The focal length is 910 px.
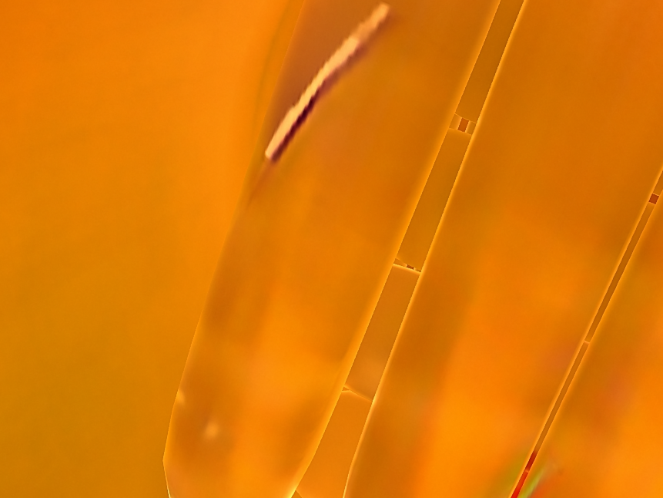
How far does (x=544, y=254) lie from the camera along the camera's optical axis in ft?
0.774

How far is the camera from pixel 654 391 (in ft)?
0.780

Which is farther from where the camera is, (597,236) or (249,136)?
(249,136)

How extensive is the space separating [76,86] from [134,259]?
3.43 inches

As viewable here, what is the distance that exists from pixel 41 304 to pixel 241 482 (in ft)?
0.299

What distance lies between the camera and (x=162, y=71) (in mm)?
349

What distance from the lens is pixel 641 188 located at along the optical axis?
0.771 feet

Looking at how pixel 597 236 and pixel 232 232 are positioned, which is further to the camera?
pixel 232 232

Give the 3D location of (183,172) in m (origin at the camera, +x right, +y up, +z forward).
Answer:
(-0.063, 0.033, 0.394)

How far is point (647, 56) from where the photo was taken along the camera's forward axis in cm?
21.7

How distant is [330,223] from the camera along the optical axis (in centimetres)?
25.4

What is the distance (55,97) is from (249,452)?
127 millimetres

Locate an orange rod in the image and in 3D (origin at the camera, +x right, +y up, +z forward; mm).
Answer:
[447, 402], at (33, -43, 256)

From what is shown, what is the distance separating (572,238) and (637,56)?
0.048m

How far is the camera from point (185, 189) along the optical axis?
399mm

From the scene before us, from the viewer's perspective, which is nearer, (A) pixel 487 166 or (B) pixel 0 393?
(A) pixel 487 166

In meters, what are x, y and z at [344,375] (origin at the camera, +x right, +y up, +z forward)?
(0.004, -0.040, 0.289)

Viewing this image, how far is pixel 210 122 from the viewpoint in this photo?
0.407 meters
